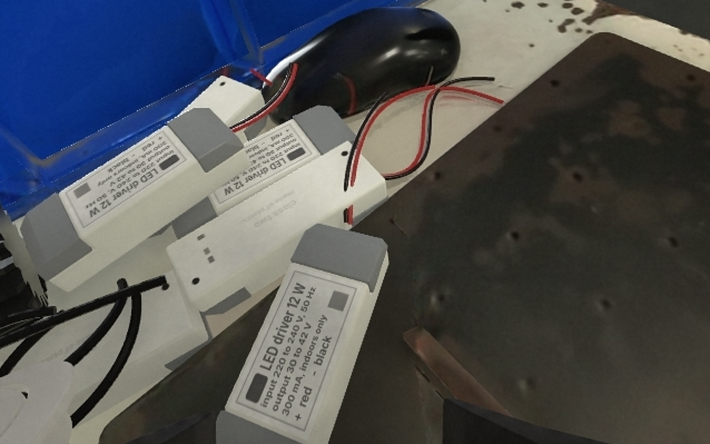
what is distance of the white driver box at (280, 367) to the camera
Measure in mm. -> 142
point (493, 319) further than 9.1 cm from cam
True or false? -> true
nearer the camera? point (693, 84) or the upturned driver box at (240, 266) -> upturned driver box at (240, 266)
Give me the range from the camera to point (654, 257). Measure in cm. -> 17
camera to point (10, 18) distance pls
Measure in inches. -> 7
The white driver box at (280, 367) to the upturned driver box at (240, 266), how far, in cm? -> 5
